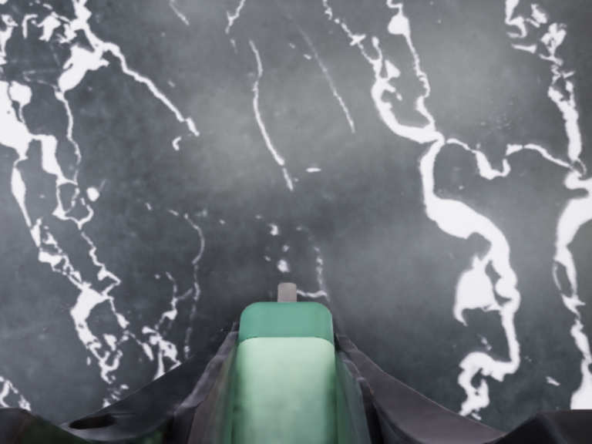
Operator: Need the closer of the spot at pixel x=68, y=13 and the green block at pixel x=301, y=388 to the camera.
Robot: green block at pixel x=301, y=388
Operator: Work out how far the spot at pixel x=456, y=66 is from the green block at pixel x=301, y=388. (Unit: m) A rough figure will do. Leave out the unit.
Robot: 0.12
Operator: Under 0.21 metres from the camera, the spot at pixel x=583, y=152? (yes/no)
Robot: Yes
